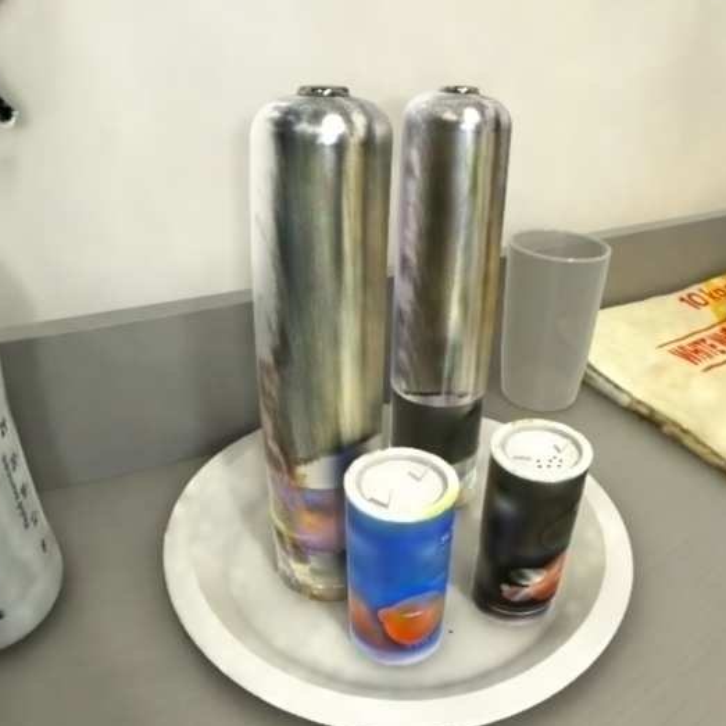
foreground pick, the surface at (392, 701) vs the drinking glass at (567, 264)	surface at (392, 701)
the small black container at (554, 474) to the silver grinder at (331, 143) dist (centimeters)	14.1
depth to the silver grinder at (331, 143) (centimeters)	17.7
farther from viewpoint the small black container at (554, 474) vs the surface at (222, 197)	surface at (222, 197)
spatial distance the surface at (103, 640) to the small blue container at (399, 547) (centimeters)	15.1
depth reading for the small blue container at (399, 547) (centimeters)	20.6
